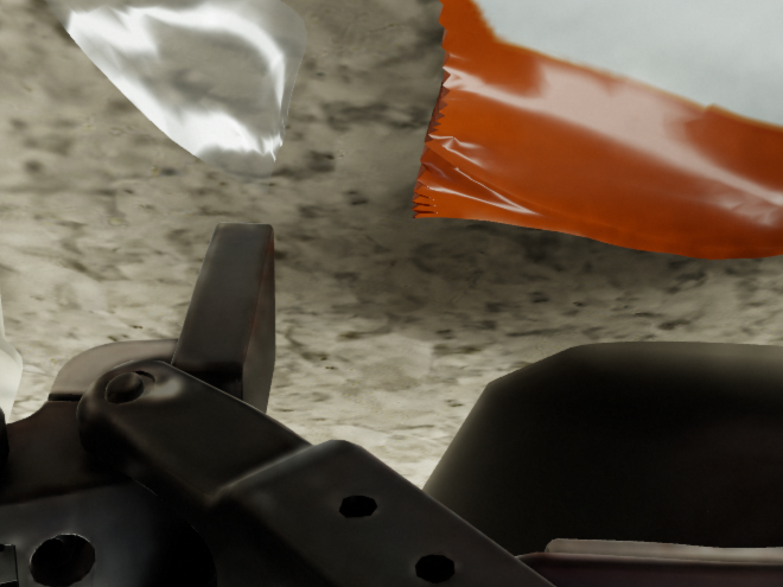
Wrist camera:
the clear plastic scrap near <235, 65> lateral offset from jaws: 53 mm left.
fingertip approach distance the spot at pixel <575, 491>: 28 mm.
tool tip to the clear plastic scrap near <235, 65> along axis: 31 mm.
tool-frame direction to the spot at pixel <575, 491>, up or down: Down.
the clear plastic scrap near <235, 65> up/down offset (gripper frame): 19 mm up.
